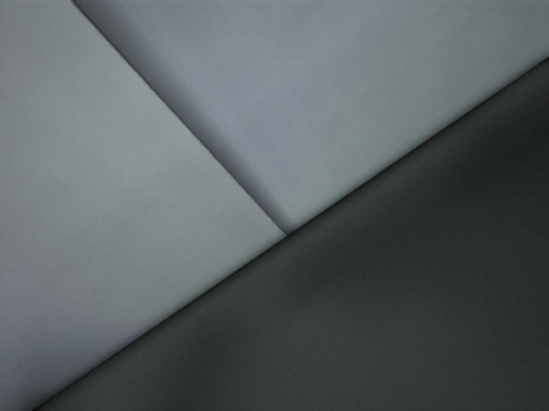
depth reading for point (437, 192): 31.8 centimeters.
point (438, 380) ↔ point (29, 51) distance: 32.7 centimeters.
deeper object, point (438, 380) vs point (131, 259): Point (131, 259).
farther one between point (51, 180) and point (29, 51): Point (51, 180).
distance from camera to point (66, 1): 15.4 centimeters.
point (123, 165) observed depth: 22.3 centimeters.
